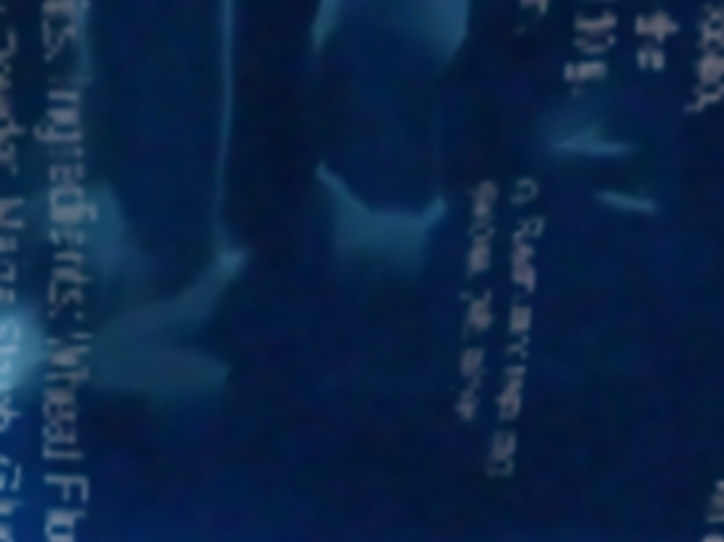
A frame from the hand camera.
point column 304, row 14 camera range: 9 cm
estimated depth of point column 476, row 320: 10 cm
range to point column 190, row 226: 9 cm
point column 50, row 346 distance from point column 681, row 6: 3 cm
